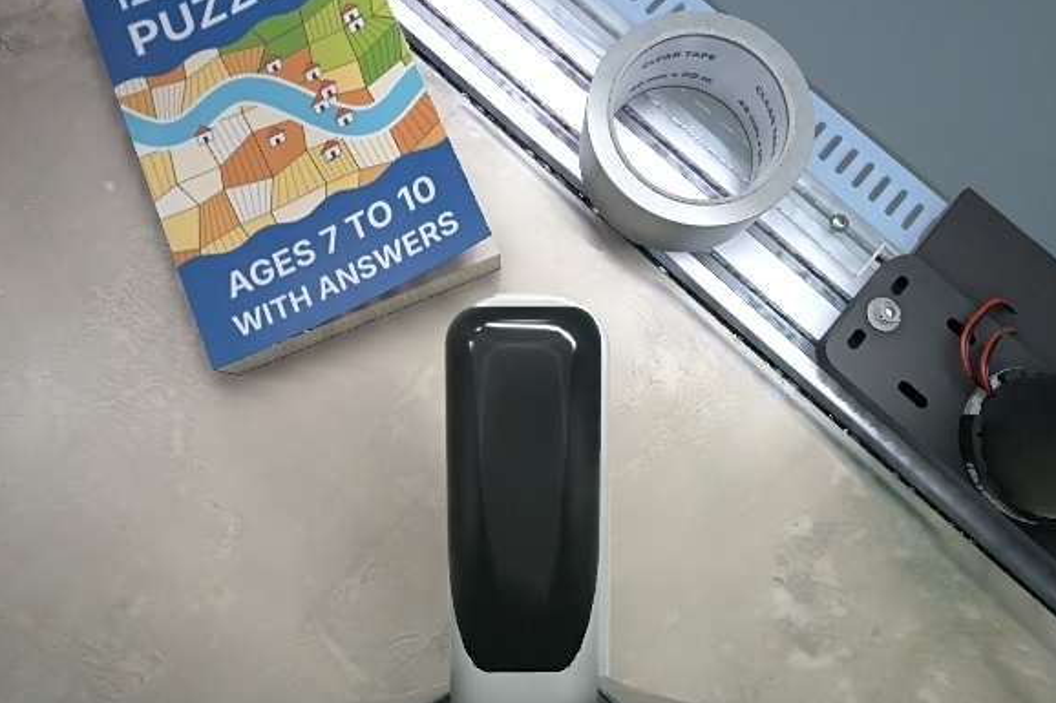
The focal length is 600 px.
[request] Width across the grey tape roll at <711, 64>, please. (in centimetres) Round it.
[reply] 10
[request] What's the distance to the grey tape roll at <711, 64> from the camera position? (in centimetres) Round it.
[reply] 28
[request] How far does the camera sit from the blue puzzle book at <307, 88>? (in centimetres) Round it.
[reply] 26
